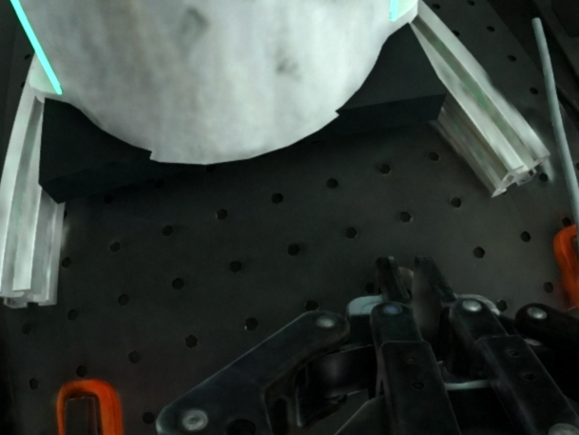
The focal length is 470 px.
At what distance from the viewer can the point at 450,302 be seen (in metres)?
0.131

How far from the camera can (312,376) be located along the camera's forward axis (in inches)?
4.59

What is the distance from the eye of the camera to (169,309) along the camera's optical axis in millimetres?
189

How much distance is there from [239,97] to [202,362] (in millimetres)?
101

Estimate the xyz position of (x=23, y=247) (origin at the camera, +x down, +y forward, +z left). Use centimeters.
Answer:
(1.1, 17.9, 11.3)

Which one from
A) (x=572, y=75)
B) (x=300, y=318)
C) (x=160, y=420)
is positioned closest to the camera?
(x=160, y=420)

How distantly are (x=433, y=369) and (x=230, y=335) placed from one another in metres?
0.107

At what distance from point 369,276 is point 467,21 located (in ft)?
0.568

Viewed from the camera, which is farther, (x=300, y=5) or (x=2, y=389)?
(x=2, y=389)

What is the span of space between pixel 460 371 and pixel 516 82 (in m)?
0.179

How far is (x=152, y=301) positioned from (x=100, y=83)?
0.295ft

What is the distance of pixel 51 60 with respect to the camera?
16.6 cm

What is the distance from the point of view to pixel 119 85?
15.5 cm

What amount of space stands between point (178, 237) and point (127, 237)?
0.94 inches

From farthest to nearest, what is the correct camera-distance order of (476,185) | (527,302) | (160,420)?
1. (476,185)
2. (527,302)
3. (160,420)

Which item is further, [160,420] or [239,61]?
[239,61]

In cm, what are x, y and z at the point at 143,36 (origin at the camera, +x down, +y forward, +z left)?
(-5.6, 13.4, 4.5)

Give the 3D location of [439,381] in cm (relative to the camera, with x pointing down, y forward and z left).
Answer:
(3.3, 8.8, -3.0)

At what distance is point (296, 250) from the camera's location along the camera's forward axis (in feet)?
0.656

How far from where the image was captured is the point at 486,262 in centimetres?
19.1

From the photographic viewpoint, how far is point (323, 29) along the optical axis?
15.2 centimetres

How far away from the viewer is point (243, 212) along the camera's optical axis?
0.206 meters

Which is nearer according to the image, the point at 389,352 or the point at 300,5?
the point at 389,352
